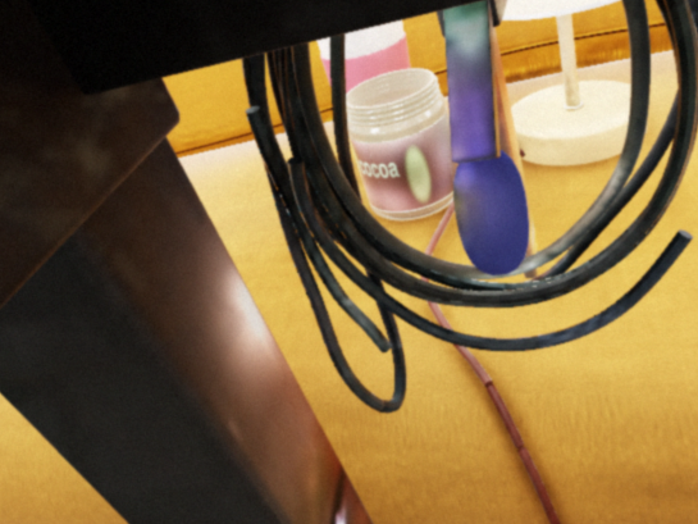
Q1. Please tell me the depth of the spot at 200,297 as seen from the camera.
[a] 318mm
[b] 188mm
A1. [b]

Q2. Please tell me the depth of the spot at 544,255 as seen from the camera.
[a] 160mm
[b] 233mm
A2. [b]

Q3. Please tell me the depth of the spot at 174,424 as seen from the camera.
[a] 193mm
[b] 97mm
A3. [a]

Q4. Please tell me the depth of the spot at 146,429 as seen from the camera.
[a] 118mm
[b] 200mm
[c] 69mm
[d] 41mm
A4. [b]

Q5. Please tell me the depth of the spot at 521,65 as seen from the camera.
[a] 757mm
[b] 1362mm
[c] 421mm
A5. [a]

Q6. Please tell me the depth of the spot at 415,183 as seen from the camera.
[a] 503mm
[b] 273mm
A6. [a]

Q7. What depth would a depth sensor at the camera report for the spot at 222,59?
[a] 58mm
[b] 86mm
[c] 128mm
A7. [c]

